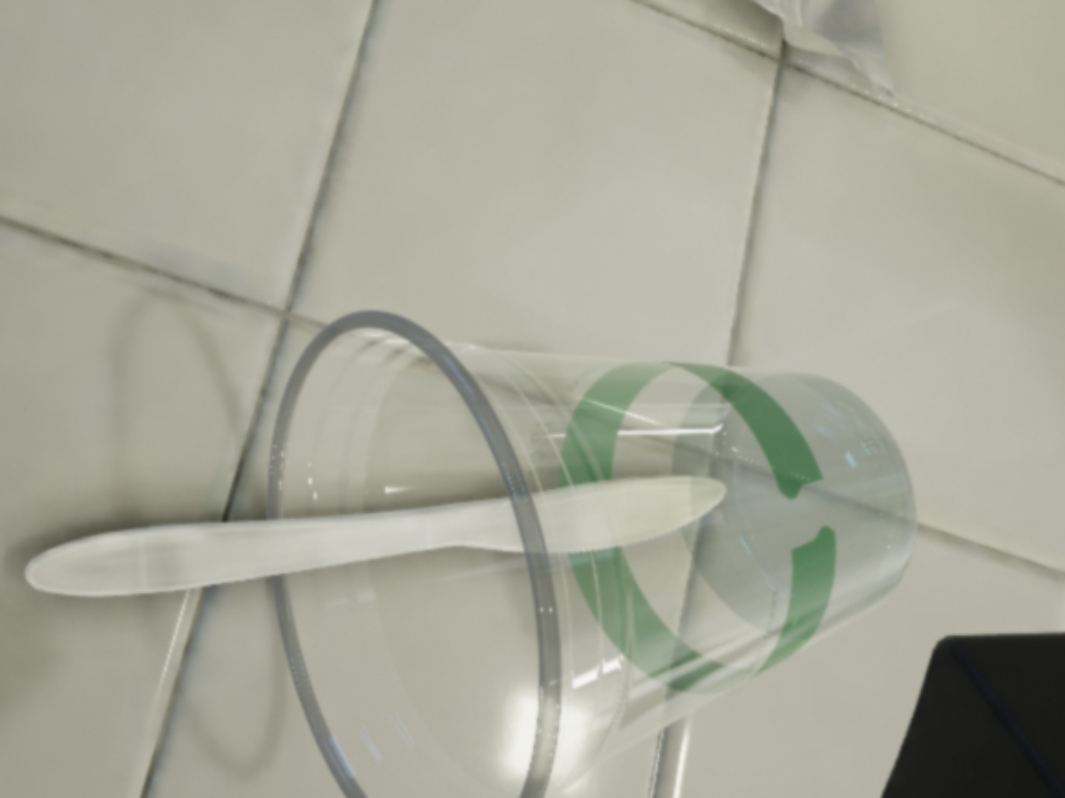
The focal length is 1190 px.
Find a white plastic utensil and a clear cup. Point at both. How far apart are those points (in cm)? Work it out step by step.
White plastic utensil: at (256, 543), depth ≈ 23.8 cm
Clear cup: at (525, 656), depth ≈ 24.8 cm
Gap across the image ≈ 6.1 cm
Depth gap = 24.8 - 23.8 = 1.0 cm
Total distance = sqrt(gap across the image^2 + depth gap^2) = sqrt(6.1^2 + 1.0^2) = 6.2 cm
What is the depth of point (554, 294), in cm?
28.3
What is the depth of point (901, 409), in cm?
30.7
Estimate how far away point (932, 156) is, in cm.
32.9
